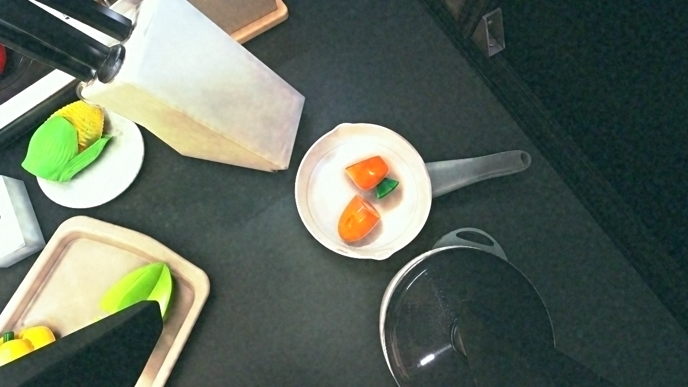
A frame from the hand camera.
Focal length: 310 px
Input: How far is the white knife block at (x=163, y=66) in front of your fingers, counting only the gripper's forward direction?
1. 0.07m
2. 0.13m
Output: 2
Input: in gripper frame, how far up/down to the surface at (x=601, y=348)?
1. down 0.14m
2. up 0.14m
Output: 1
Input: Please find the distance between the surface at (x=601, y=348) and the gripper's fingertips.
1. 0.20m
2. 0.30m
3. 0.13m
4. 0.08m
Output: 2
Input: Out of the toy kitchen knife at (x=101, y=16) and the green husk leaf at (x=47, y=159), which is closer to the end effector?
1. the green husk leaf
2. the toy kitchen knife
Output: 2
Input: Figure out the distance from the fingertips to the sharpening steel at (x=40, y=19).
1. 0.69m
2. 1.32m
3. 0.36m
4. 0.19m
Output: 4
